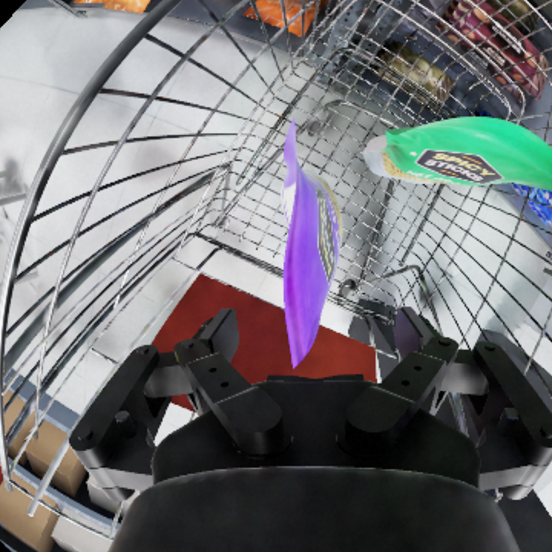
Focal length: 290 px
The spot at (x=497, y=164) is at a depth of 18.8 cm.
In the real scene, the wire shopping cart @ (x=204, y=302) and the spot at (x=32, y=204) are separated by 24.7 cm, point to point.
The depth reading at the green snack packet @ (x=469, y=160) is 20.2 cm.
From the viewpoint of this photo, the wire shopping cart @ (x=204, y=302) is 33.1 cm away.
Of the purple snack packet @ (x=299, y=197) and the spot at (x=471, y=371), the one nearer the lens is the spot at (x=471, y=371).
